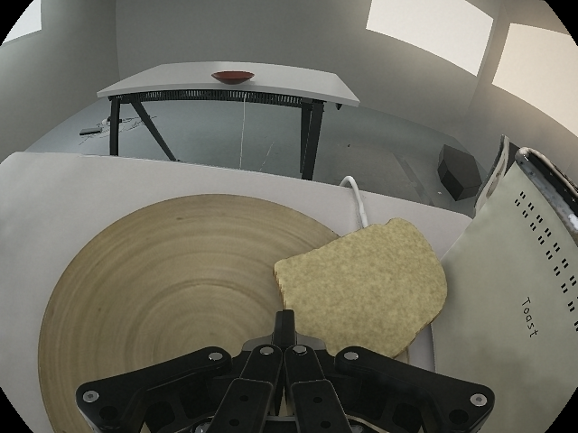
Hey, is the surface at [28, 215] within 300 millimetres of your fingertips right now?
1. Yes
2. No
2
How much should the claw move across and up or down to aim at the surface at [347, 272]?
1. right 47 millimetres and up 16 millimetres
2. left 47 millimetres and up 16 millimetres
1
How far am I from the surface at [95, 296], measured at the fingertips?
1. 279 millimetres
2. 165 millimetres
2
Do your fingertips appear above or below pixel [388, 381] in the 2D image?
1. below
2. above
2
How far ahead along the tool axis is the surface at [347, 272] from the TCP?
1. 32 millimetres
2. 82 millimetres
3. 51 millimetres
3
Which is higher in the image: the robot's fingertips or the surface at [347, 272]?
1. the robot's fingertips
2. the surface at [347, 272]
2
